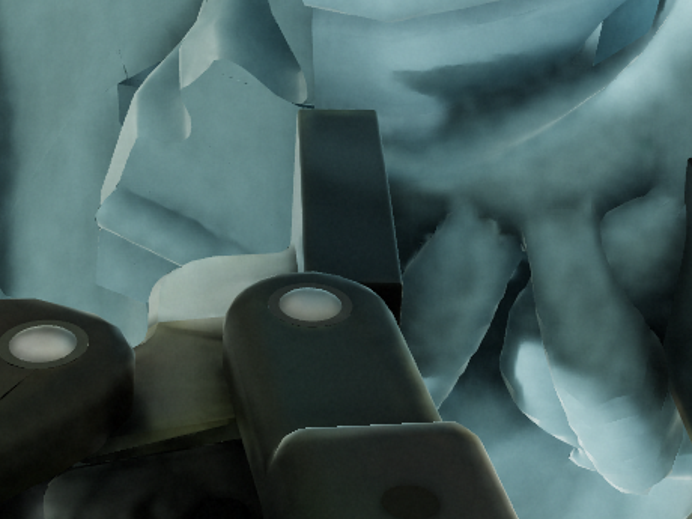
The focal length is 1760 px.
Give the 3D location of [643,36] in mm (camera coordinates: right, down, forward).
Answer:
(29, -22, 170)

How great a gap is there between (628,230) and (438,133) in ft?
0.083

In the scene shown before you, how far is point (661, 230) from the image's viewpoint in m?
0.157

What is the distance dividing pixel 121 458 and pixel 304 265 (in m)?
0.025

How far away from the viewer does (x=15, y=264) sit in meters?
0.242

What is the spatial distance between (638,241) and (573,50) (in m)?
0.024

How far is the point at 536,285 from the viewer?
0.159 meters

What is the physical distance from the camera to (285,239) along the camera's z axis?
196 millimetres

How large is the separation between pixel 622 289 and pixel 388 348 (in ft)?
0.154

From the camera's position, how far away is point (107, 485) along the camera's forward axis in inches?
4.52

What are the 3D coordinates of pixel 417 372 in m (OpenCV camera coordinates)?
(0.005, 0.007, 0.115)

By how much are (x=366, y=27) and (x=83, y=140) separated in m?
0.076

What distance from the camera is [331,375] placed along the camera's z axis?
4.47 inches

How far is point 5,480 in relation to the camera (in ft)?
0.353

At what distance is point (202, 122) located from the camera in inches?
7.59

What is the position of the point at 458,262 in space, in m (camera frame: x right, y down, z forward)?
(0.010, 0.000, 0.159)

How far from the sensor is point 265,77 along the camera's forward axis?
0.188 m
